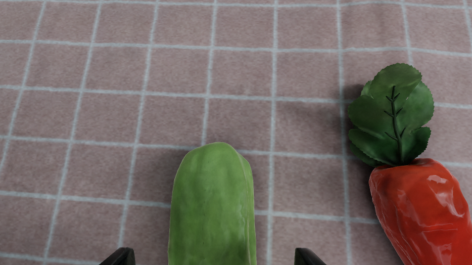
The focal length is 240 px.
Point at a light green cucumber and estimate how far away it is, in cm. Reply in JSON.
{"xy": [219, 251], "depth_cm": 11.0}
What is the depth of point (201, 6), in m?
0.192
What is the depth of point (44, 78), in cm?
18.5
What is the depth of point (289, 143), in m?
0.165
